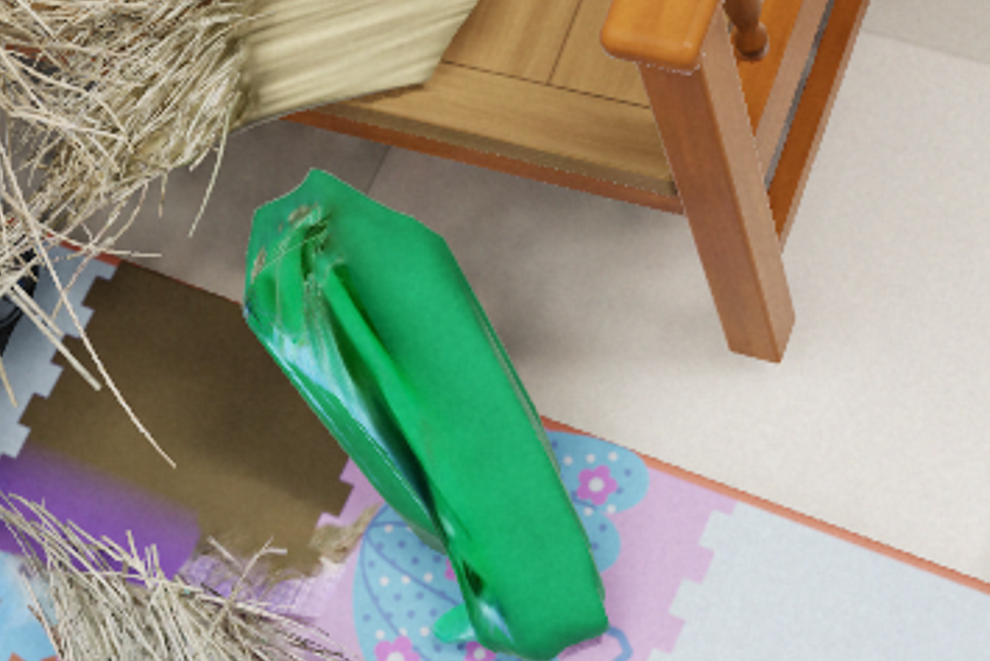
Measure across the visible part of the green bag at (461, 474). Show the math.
Physical size ≈ 54.5 cm
Opposite edges: (291, 190), (565, 647)
Size in pixels = √((565 − 291)² + (647 − 190)²) = 533 px
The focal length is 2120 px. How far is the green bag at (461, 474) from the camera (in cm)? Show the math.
Distance = focal length × physical size / size in pixels = 2120 × 54.5 / 533 = 216.8 cm
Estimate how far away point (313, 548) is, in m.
2.335
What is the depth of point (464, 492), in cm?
213.5
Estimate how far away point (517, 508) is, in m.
2.135
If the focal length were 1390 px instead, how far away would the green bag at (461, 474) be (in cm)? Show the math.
Distance = focal length × physical size / size in pixels = 1390 × 54.5 / 533 = 142.1 cm
